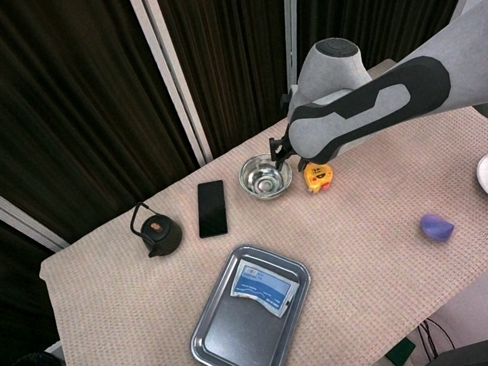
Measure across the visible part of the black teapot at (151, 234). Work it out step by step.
True size ≈ 8.4 cm
Opposite edges: (145, 246), (163, 215)
Size in the image = √((163 − 145)² + (246 − 215)²) = 36 px
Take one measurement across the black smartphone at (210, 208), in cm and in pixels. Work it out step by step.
True size ≈ 7.2 cm
Opposite edges: (198, 210), (225, 207)
Size in the image = √((225 − 198)² + (210 − 207)²) = 27 px
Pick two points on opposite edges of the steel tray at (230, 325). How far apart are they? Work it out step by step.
True size ≈ 19.2 cm
Opposite edges: (208, 298), (295, 326)
Size in the image = √((295 − 208)² + (326 − 298)²) = 91 px
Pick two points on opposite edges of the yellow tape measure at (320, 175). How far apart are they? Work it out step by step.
True size ≈ 7.1 cm
Opposite edges: (305, 180), (332, 173)
Size in the image = √((332 − 305)² + (180 − 173)²) = 28 px
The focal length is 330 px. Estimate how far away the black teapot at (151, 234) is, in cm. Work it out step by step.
Depth = focal length × true size ÷ size in the image = 330 × 8.4 ÷ 36 = 77.0 cm
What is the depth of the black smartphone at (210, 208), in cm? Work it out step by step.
Depth = focal length × true size ÷ size in the image = 330 × 7.2 ÷ 27 = 88.0 cm
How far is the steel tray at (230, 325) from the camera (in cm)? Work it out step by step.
Depth = focal length × true size ÷ size in the image = 330 × 19.2 ÷ 91 = 69.6 cm
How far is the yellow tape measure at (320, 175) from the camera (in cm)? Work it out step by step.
Depth = focal length × true size ÷ size in the image = 330 × 7.1 ÷ 28 = 83.7 cm
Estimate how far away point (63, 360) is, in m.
1.158
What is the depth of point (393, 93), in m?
0.372
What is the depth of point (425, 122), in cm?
91.7
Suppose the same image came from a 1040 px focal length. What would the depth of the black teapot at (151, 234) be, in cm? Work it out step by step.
Depth = focal length × true size ÷ size in the image = 1040 × 8.4 ÷ 36 = 242.7 cm
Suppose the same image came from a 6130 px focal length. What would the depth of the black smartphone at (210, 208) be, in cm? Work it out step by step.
Depth = focal length × true size ÷ size in the image = 6130 × 7.2 ÷ 27 = 1634.7 cm
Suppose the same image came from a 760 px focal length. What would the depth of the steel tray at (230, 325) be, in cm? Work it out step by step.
Depth = focal length × true size ÷ size in the image = 760 × 19.2 ÷ 91 = 160.4 cm
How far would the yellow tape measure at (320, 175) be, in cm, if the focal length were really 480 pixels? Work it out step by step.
Depth = focal length × true size ÷ size in the image = 480 × 7.1 ÷ 28 = 121.7 cm
